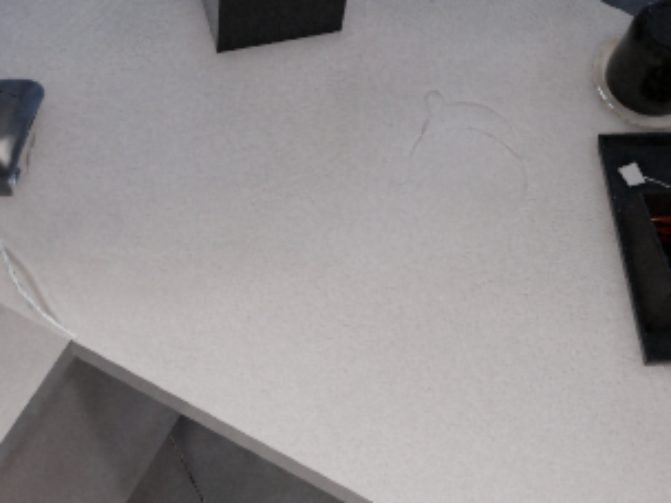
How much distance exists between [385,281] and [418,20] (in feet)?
0.990

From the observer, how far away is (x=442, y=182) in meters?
1.370

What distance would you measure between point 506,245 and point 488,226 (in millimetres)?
25

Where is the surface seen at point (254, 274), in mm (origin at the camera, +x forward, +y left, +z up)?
(1305, 74, -21)

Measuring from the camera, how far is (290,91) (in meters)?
1.401

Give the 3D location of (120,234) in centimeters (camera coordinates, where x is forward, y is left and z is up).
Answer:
(131.0, 19.8, 1.5)

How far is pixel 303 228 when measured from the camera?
133.2cm

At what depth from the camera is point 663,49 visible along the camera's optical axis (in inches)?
53.01

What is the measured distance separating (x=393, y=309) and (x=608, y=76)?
33.8 cm

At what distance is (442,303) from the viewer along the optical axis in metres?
1.310

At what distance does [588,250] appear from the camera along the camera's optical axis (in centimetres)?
135.0

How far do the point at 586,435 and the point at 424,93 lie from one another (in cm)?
37.3

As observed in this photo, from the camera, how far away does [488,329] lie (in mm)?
1302

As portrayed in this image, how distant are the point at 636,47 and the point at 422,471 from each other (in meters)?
0.454

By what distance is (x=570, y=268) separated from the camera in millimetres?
1340

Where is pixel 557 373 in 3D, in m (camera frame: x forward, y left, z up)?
(1.289, -0.197, -0.108)

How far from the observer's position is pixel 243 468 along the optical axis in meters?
2.099

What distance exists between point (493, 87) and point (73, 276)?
459mm
